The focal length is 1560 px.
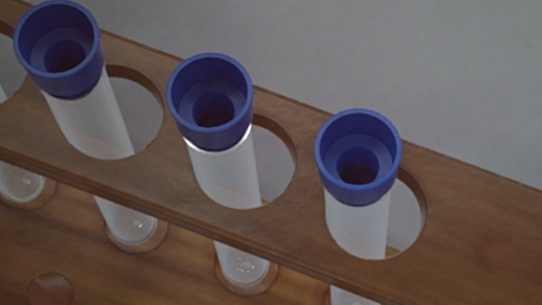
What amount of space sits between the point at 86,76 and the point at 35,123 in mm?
37

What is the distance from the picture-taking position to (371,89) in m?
0.423

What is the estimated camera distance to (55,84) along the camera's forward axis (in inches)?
11.49

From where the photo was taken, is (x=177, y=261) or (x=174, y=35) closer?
(x=177, y=261)

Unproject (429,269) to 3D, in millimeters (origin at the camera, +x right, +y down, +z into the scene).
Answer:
(32, 24, 319)

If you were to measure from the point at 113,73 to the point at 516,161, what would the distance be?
0.426ft

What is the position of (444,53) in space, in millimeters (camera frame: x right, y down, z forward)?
(48, -27, 428)

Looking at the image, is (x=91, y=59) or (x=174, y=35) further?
(x=174, y=35)

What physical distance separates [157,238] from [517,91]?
0.355ft

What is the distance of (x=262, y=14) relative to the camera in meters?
0.430

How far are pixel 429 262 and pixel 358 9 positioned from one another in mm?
129

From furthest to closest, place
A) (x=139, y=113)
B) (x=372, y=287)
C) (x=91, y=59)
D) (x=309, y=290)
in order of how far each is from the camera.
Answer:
(x=139, y=113) → (x=309, y=290) → (x=372, y=287) → (x=91, y=59)

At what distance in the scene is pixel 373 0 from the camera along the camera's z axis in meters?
0.433

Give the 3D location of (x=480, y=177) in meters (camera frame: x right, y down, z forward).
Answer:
(0.044, 0.005, 0.326)

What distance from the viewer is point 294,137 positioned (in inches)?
12.89

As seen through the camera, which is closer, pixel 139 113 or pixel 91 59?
pixel 91 59

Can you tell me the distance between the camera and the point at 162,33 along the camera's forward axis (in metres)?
0.426

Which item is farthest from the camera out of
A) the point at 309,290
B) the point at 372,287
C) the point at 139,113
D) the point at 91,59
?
the point at 139,113

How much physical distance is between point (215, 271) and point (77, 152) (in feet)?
0.250

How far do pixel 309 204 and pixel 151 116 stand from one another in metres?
0.105

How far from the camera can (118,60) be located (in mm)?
332

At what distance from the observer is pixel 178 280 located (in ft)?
1.269

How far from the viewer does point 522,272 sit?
1.048 feet
